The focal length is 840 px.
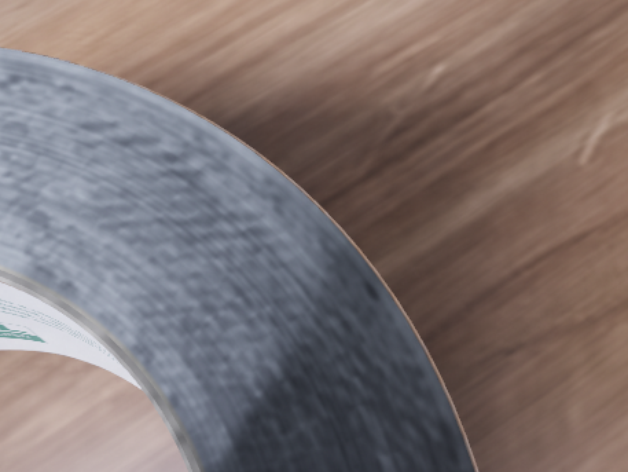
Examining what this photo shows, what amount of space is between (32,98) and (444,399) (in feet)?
0.191

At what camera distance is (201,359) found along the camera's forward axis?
88 millimetres

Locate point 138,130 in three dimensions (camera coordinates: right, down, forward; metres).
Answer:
(-0.020, -0.012, 0.097)

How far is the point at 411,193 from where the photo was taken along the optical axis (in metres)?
0.185

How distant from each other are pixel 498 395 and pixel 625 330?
31 mm

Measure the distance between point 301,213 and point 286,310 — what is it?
0.44 inches

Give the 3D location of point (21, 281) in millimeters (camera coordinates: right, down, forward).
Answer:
(-32, 5, 90)

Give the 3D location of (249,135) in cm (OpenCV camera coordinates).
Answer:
(-1.4, -2.2, 18.6)

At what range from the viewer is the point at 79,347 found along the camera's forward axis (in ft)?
0.398

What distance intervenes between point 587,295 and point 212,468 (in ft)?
0.391

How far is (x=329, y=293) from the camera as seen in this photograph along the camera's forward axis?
0.091 m

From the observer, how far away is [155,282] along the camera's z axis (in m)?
0.091

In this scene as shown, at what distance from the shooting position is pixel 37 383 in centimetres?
17.0

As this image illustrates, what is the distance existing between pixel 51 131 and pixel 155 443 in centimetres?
8.9

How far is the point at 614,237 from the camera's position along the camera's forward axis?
0.605 ft

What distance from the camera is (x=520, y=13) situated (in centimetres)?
19.8

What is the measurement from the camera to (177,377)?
0.087 meters
